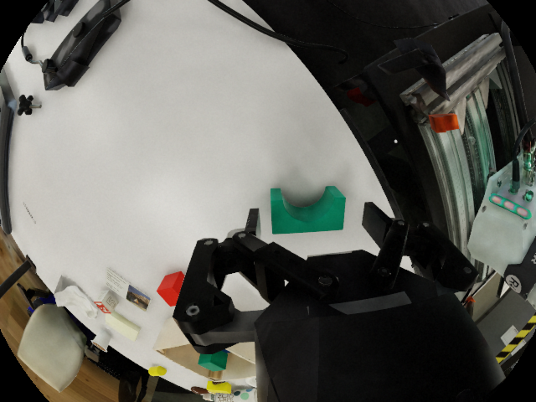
| the printed card lateral offset from the gripper axis | left 26.5 centimetres |
| the spot at pixel (108, 132) lateral offset from the gripper axis | left 20.5 centimetres |
| the spot at pixel (316, 157) lateral offset from the gripper axis | right 0.7 centimetres |
